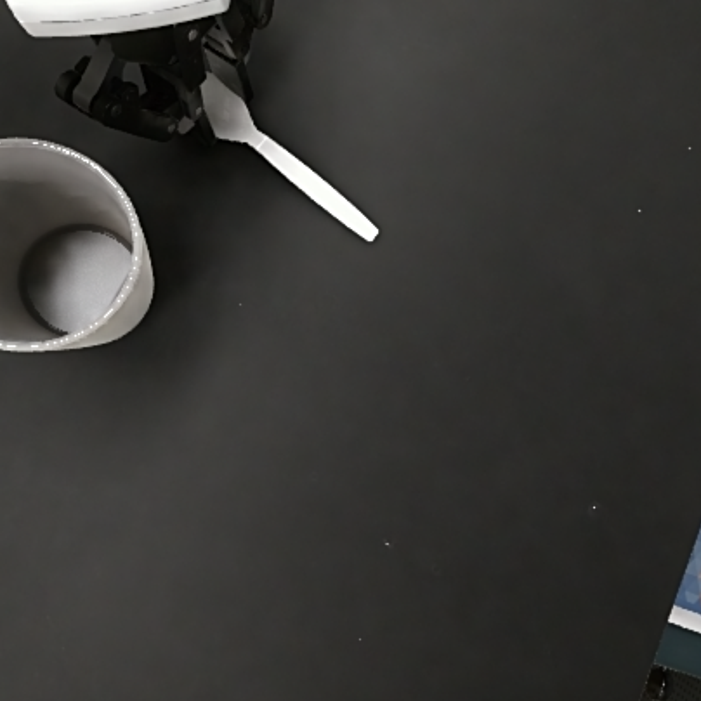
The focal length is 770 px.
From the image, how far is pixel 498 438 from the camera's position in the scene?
48.0cm

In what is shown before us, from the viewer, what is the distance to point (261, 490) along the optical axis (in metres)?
0.46

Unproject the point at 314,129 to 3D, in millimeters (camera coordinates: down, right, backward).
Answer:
(-134, -19, -472)

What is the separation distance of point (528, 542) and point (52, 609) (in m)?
0.27

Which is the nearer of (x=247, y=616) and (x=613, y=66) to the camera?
(x=247, y=616)

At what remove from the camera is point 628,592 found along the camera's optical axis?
0.49 m

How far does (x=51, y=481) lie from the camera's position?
1.462 feet

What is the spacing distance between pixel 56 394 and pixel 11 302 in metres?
0.06

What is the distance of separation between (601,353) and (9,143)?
0.35 metres

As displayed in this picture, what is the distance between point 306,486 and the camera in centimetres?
46.3

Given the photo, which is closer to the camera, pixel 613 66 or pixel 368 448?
pixel 368 448

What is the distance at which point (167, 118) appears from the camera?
39.4cm

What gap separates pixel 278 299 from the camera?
18.32 inches

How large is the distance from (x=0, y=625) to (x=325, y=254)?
0.867ft

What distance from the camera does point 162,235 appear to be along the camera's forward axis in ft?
1.50

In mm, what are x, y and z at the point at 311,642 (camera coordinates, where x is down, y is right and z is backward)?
(171, -21, -460)
